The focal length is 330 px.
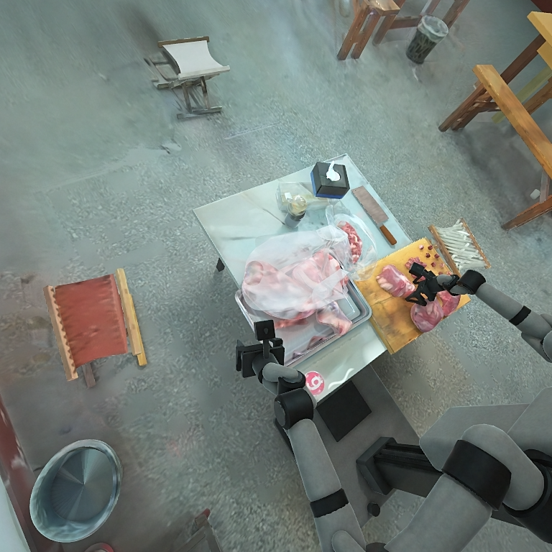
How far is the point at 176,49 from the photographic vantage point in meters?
1.749

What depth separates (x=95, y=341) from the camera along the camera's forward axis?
112.2 cm

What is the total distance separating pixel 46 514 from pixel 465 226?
2.138 m

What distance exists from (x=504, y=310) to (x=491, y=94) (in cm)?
196.1

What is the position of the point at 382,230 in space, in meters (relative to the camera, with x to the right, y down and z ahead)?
(0.452, -0.194, 1.426)

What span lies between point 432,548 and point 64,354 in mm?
1068

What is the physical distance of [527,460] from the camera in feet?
1.738

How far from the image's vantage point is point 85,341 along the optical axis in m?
1.110

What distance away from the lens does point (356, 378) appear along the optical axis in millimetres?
1414

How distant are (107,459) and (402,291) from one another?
3.890ft

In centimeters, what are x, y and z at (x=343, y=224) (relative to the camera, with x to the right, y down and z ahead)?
(26.8, -20.5, 133.5)

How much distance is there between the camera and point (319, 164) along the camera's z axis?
1.292 m

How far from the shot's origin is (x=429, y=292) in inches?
47.40

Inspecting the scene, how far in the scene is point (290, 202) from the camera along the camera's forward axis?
3.976ft

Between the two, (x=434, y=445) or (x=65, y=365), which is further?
(x=65, y=365)

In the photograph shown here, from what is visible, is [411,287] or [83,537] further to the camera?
[411,287]

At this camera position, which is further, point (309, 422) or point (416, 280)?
point (416, 280)
